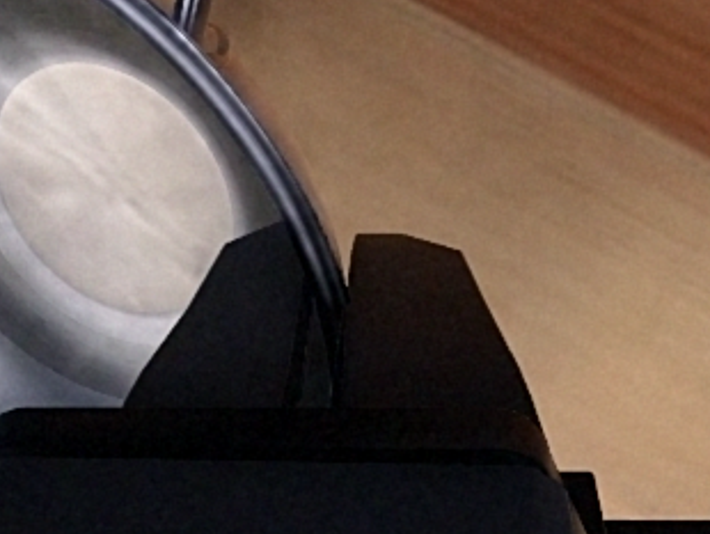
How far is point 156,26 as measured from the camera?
0.100 meters

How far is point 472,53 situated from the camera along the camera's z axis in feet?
0.521

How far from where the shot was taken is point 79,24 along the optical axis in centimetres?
14.0

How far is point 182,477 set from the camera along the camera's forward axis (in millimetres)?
55

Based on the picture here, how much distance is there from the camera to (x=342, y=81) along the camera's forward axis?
17.0cm

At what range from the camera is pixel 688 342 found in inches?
6.54

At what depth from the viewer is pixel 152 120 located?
14.5 cm

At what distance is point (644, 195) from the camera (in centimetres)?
15.8

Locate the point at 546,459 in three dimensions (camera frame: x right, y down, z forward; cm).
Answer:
(0.9, 0.9, 5.6)

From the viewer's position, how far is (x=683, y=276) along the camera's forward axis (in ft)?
0.529

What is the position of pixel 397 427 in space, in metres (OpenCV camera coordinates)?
(0.002, 0.008, 0.056)
